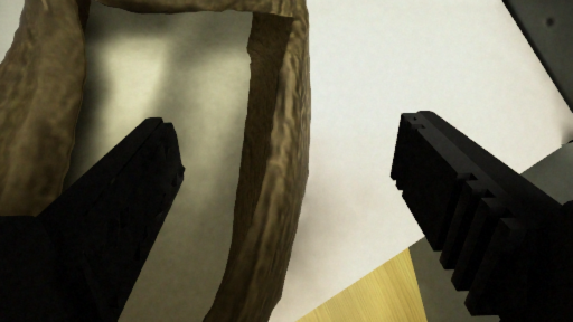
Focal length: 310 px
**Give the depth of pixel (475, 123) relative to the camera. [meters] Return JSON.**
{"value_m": 0.178}

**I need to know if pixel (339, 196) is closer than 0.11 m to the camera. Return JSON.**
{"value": false}

